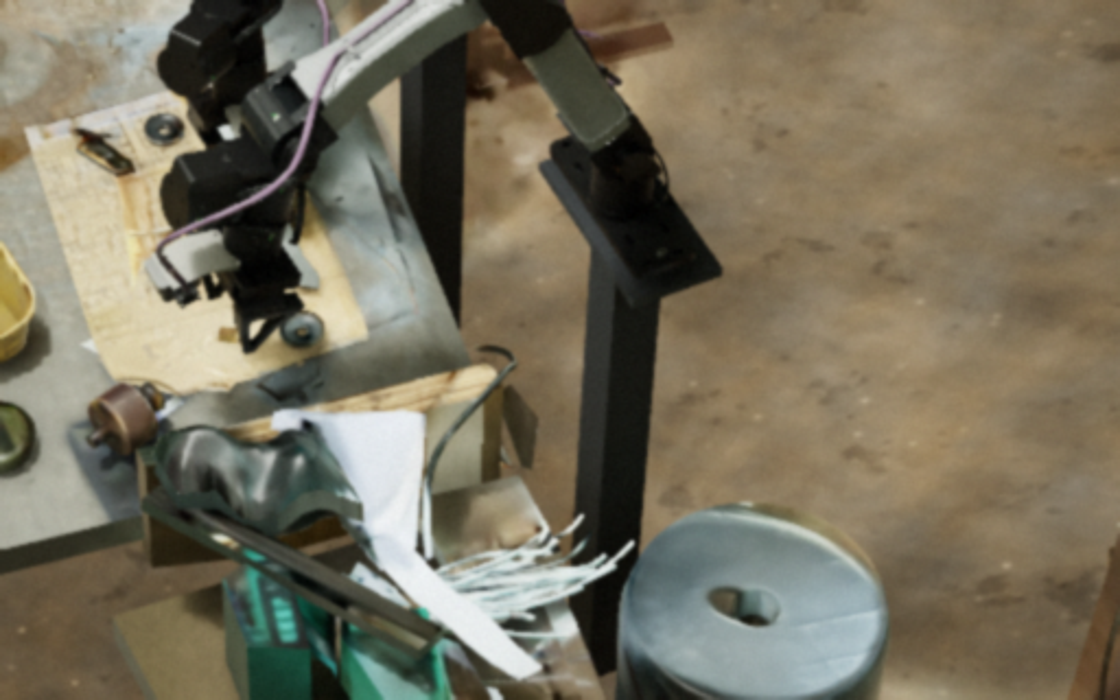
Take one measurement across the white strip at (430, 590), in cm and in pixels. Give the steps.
True size ≈ 19.9 cm
Endpoints: (369, 537), (528, 675)
Size in pixels = √((528 - 369)² + (675 - 537)²) = 211 px
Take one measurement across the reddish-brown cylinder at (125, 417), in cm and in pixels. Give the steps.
True size ≈ 7.0 cm
Endpoints: (123, 454), (128, 383)
Size in pixels = √((128 - 123)² + (454 - 383)²) = 71 px
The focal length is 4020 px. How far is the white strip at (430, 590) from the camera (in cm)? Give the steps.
Distance = focal length · true size / size in pixels = 4020 · 19.9 / 211 = 379.1 cm
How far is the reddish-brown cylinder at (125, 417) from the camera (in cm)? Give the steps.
Distance = focal length · true size / size in pixels = 4020 · 7.0 / 71 = 396.3 cm
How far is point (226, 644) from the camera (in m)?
3.768
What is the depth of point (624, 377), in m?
4.266
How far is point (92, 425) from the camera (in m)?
3.902
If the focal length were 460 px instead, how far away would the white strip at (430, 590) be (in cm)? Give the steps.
Distance = focal length · true size / size in pixels = 460 · 19.9 / 211 = 43.4 cm
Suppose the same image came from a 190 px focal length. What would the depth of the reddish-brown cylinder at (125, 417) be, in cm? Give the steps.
Distance = focal length · true size / size in pixels = 190 · 7.0 / 71 = 18.7 cm
